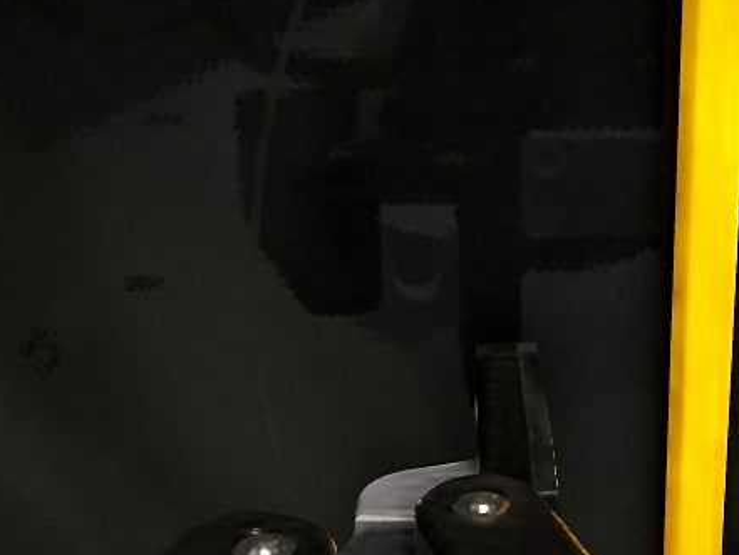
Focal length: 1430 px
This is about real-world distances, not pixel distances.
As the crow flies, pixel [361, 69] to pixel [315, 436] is 5 centimeters.
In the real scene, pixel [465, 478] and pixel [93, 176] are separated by 7 centimeters, point to point.
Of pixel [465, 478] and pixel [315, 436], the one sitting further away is pixel [315, 436].
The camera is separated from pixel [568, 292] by 18 centimeters.
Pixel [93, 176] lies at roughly 18 centimeters from the camera.
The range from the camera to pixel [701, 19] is 16 centimeters.
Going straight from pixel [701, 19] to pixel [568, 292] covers 4 centimeters.
